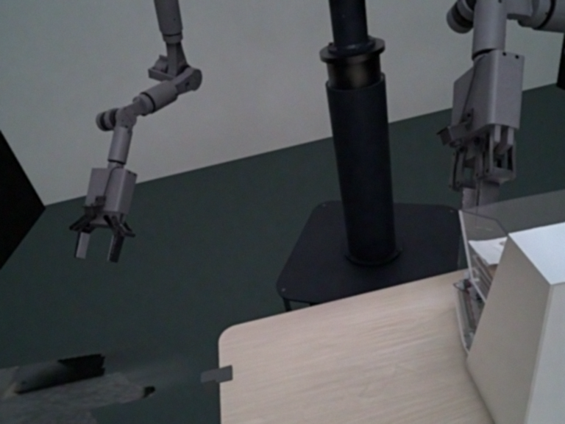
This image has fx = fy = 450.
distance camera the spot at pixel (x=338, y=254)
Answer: 1.49 m
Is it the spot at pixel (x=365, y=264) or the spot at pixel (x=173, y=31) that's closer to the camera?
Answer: the spot at pixel (x=173, y=31)
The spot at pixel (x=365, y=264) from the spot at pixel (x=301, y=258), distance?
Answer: 0.22 m
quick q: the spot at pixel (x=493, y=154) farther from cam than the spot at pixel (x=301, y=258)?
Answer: no
